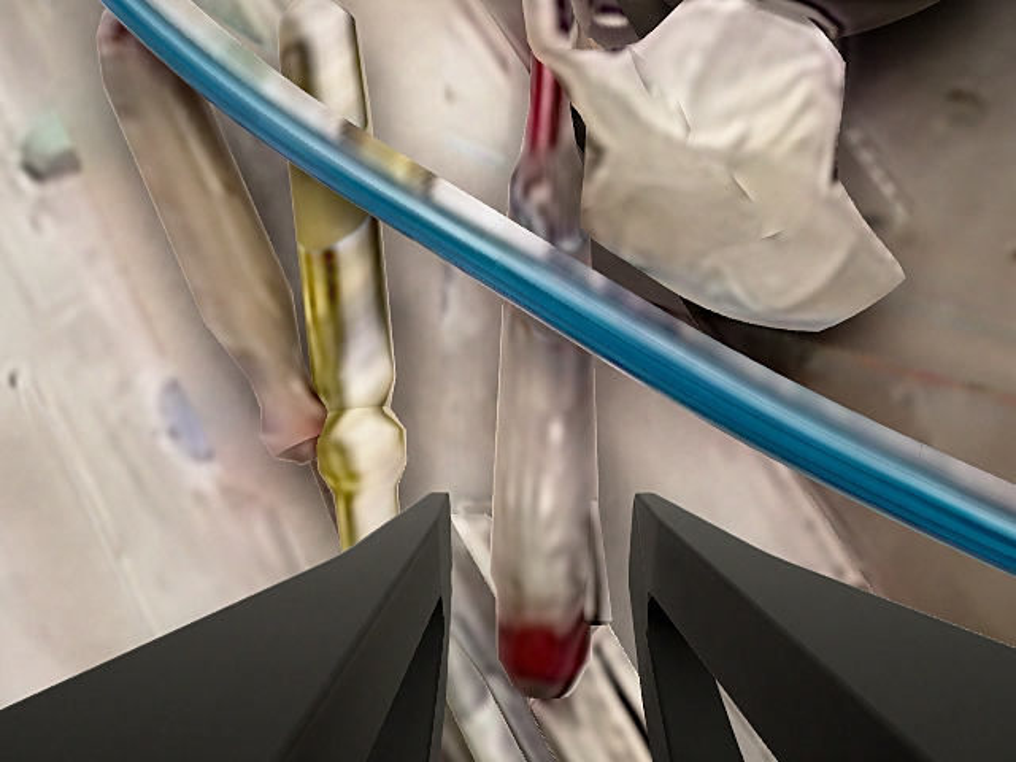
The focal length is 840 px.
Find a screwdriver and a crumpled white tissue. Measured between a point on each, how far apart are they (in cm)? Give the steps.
Screwdriver: pixel (159, 115), depth: about 13.5 cm
Crumpled white tissue: pixel (729, 159), depth: about 12.2 cm
Offset in the image plane: about 8.9 cm
Depth offset = 13.5 - 12.2 = 1.3 cm
Straight-line distance = sqrt(offset in the image plane^2 + depth offset^2) = sqrt(8.9^2 + 1.3^2) = 9.0 cm
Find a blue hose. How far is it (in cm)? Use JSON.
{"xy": [319, 134], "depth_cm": 12.5}
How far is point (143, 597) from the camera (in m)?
0.14
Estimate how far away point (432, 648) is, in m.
0.10
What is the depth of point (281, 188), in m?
0.15
